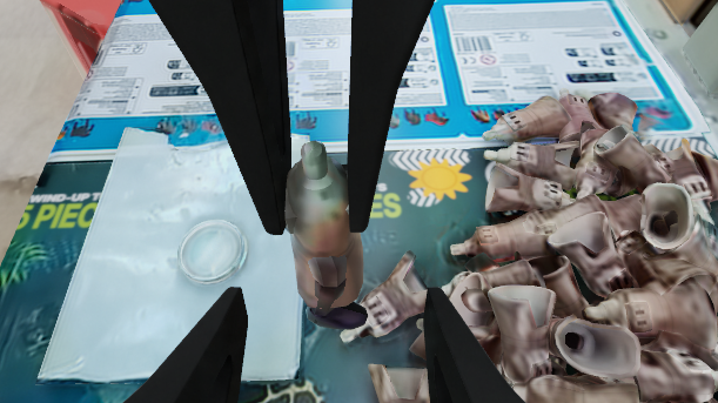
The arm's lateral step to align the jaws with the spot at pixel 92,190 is 149 mm left.
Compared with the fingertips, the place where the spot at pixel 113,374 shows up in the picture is lower.
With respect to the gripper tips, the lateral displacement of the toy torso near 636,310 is 120 mm right.
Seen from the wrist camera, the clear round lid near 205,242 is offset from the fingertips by 74 mm left.
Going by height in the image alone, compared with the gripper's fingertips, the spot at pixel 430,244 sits higher.
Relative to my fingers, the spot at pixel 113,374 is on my left.
